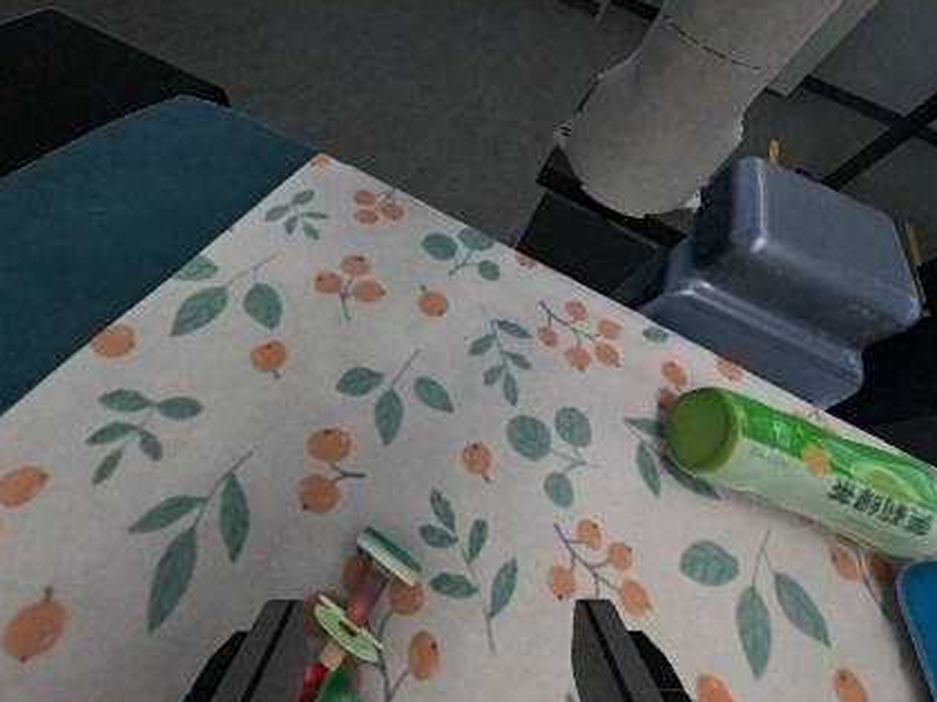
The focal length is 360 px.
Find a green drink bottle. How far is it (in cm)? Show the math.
Pixel: (889, 520)
Endpoints: (800, 512), (833, 434)
Apparent size = sqrt((833 - 800)**2 + (512 - 434)**2) = 85 px
Physical size ~ 5.7 cm
Depth = focal length * physical size / apparent size = 360 * 5.7 / 85 = 24.1 cm
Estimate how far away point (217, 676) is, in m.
0.067
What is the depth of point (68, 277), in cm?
26.0
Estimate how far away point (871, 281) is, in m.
0.394
